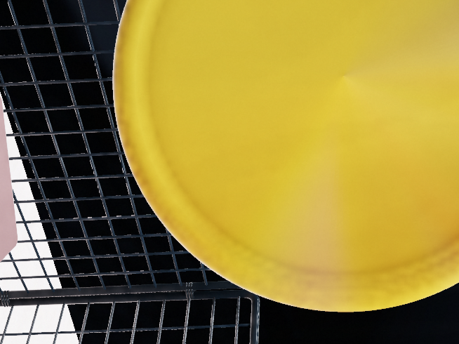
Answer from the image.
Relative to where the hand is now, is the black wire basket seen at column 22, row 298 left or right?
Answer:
left
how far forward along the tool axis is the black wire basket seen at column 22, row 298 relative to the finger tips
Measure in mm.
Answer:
261 millimeters
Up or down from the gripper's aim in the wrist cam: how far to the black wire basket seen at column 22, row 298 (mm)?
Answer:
167 millimeters down
